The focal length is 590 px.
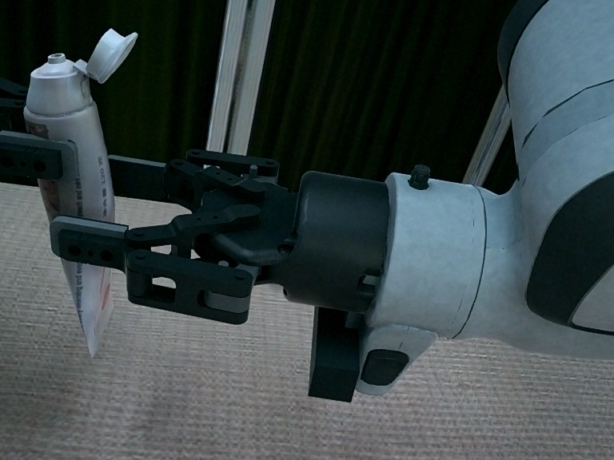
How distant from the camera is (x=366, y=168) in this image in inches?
37.97

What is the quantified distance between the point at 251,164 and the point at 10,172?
138 millimetres

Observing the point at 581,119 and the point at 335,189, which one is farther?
the point at 335,189

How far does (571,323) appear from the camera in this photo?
267mm

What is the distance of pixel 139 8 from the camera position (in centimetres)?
74.6

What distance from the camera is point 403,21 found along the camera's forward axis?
0.834 metres

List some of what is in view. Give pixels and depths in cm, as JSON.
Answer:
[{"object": "toothpaste tube", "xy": [65, 88], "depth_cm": 28.4}]

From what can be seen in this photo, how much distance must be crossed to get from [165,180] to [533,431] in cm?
39.0

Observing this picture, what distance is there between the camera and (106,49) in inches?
10.89

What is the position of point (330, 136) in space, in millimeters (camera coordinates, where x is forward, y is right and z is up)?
(908, 37, 146)

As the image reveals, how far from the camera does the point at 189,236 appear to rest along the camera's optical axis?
0.964 feet

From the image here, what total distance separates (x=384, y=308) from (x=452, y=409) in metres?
0.265

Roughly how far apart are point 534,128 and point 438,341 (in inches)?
14.35

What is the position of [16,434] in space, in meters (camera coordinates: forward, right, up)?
(0.405, -0.201, -0.141)

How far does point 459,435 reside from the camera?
495 mm

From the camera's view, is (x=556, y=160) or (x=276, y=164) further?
(x=276, y=164)

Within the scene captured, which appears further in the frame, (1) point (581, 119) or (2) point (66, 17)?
(2) point (66, 17)

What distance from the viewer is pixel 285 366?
51.6 centimetres
